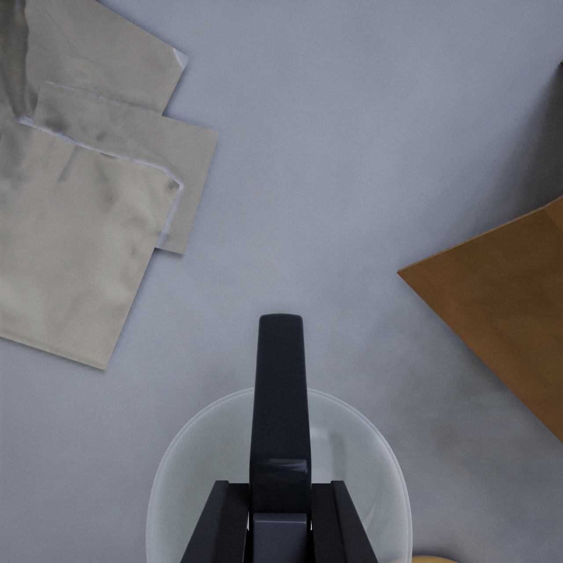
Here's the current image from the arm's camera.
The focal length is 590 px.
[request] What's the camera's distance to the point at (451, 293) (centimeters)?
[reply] 23.7
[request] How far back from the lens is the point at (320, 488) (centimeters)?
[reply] 19.4
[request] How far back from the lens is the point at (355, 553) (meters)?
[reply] 0.155
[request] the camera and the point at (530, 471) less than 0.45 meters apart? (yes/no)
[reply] yes
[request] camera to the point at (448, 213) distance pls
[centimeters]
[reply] 27.7
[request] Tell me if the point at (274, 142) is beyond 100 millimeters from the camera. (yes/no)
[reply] yes
